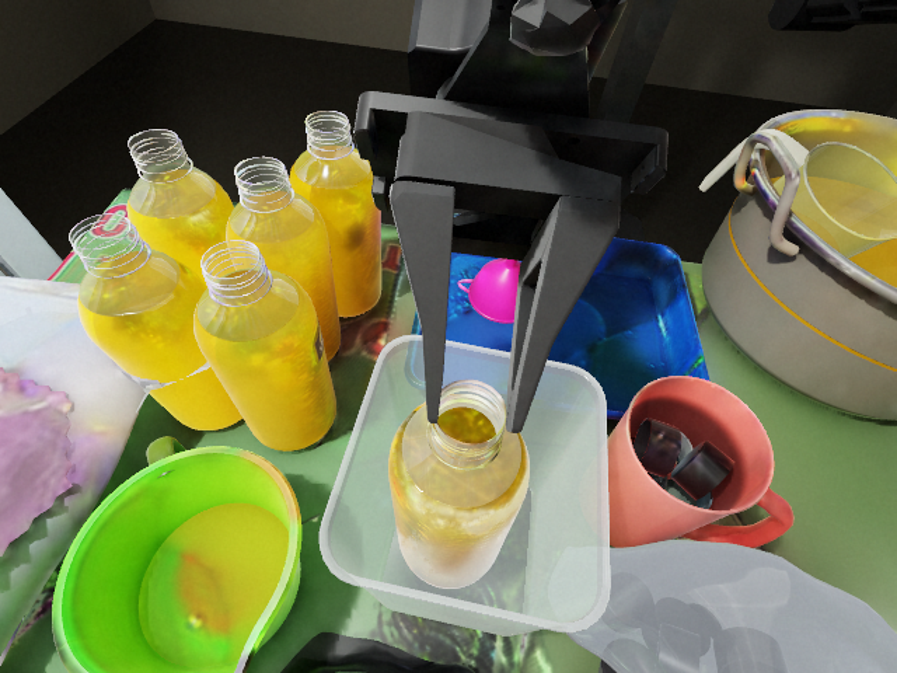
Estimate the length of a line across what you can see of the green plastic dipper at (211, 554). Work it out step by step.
True size: about 10.8 cm
Edges: (67, 554), (299, 554)
Size in pixels = 299 - 67 = 232 px
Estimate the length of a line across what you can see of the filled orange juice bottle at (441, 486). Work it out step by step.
True size: about 5.8 cm
Edges: (391, 494), (529, 473)
Size in pixels = sqrt((529 - 391)^2 + (494 - 473)^2) = 140 px
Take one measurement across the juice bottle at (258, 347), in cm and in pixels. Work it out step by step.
True size: about 6.1 cm
Edges: (215, 374), (315, 312)
Size in pixels = sqrt((315 - 215)^2 + (374 - 312)^2) = 118 px
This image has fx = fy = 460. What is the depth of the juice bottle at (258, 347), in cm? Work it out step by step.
Distance = focal length * true size / size in pixels = 460 * 6.1 / 118 = 23.8 cm
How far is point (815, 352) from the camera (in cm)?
35.0
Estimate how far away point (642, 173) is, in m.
0.15
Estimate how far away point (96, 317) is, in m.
0.23
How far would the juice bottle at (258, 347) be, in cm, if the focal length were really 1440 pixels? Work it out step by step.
Distance = focal length * true size / size in pixels = 1440 * 6.1 / 118 = 74.4 cm
